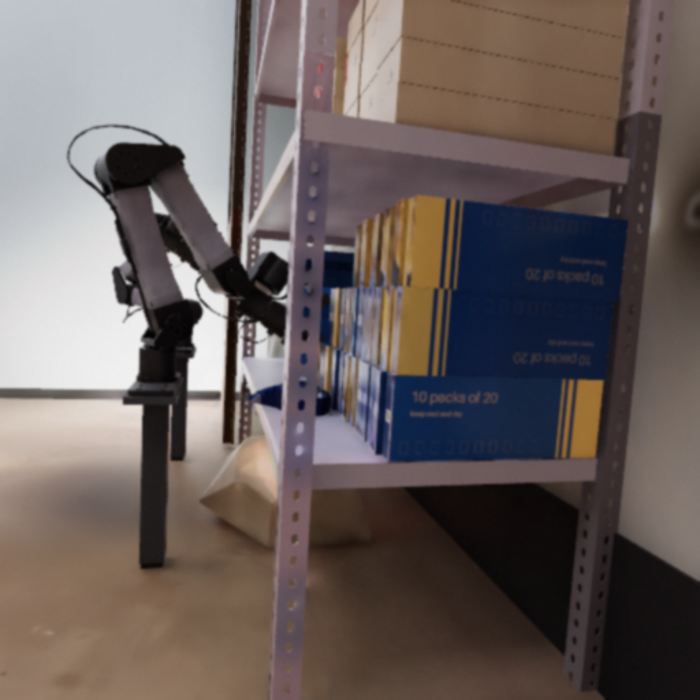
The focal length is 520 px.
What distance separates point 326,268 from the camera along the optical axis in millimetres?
1476

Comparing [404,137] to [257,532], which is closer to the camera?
[404,137]

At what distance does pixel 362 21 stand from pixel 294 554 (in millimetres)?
705

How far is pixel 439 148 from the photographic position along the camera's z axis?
1.877ft

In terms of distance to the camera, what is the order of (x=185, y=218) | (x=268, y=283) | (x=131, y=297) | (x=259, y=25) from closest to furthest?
(x=185, y=218) < (x=268, y=283) < (x=259, y=25) < (x=131, y=297)

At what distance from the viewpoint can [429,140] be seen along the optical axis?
0.568 metres

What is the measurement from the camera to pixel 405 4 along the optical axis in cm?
55.9

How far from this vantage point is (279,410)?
833mm

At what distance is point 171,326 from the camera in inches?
35.04

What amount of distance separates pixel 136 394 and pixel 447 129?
598mm

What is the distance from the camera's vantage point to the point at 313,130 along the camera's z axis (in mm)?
537

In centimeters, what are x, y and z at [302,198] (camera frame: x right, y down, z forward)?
(-4.9, -15.7, 54.2)

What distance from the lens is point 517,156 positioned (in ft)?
1.955

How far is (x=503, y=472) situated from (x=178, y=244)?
1.200 m

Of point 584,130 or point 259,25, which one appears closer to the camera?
point 584,130

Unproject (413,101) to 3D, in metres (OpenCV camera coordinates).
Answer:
(0.070, -0.272, 0.572)

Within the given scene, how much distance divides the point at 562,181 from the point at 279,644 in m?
0.703
